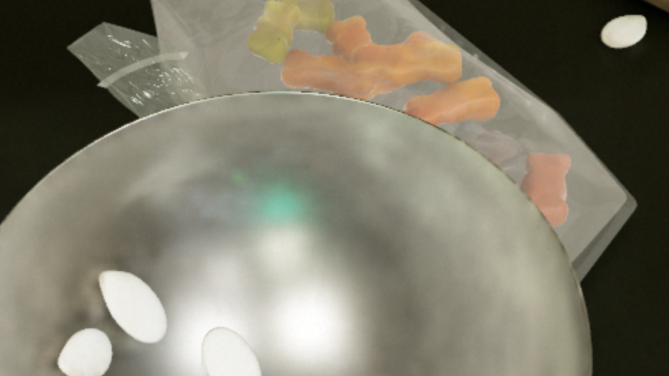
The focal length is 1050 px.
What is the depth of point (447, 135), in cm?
23.1
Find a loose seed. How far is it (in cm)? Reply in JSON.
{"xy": [619, 29], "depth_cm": 33.5}
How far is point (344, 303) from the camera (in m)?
0.260
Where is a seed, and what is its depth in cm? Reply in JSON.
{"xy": [237, 375], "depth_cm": 25.3}
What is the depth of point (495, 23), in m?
0.342
